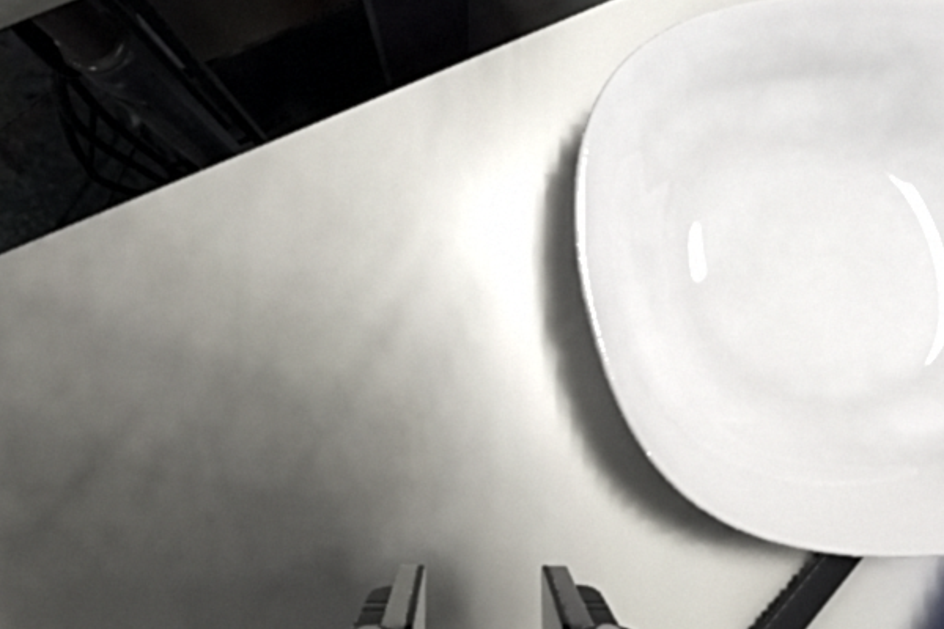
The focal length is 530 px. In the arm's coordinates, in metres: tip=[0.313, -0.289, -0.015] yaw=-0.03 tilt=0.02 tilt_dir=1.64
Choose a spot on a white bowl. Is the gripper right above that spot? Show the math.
White bowl: at (889, 293)
Spot straight below the gripper: (478, 528)
Gap right in the picture ~ 0.175 m
Gap up in the picture ~ 0.096 m
Picture right, in the arm's axes = (cos(yaw), sin(yaw)) = (cos(-0.03), sin(-0.03)) = (1.000, -0.030)
Picture up, in the arm's axes = (-sin(yaw), cos(yaw)) = (0.030, 1.000)
Move = gap right * picture right + gap up * picture up = 0.175 * (1.000, -0.030) + 0.096 * (0.030, 1.000) = (0.178, 0.091) m
Target = tip + move = (0.313, -0.289) + (0.178, 0.091) = (0.491, -0.198) m
Length of the move = sqrt(0.178**2 + 0.091**2) = 0.200 m
Lined up (within 0.02 m)? 0.200 >= 0.02, so no
